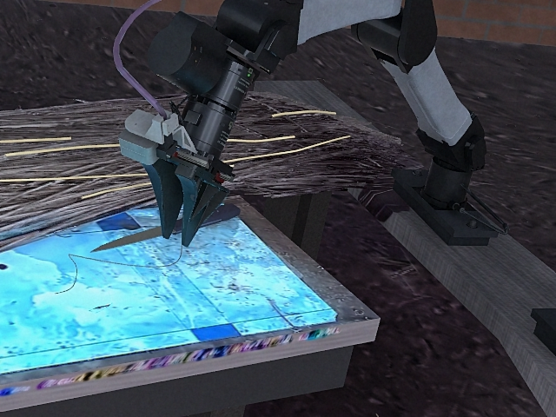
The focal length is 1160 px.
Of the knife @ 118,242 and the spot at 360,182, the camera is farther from the spot at 360,182.
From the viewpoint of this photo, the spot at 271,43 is 1.2 meters away.
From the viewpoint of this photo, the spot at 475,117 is 1.6 meters away.
